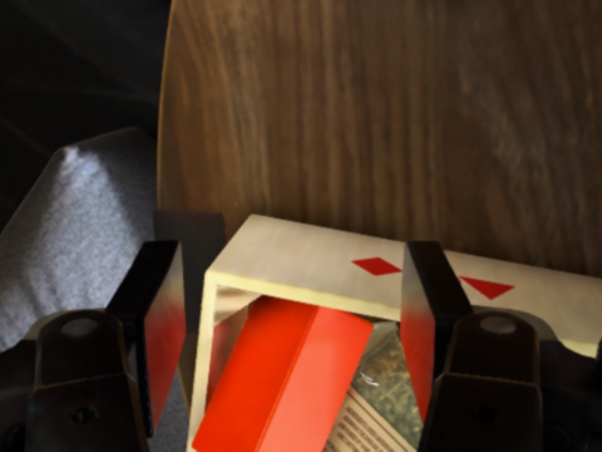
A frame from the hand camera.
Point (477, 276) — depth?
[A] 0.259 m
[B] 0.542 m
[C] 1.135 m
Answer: [A]
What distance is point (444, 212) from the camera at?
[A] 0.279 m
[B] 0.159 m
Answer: [A]
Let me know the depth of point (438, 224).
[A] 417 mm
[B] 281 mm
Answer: [B]
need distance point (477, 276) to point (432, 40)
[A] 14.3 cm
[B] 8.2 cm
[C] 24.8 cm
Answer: [B]
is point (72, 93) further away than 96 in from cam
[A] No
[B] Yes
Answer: [A]
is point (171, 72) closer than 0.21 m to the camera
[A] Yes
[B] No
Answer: [B]
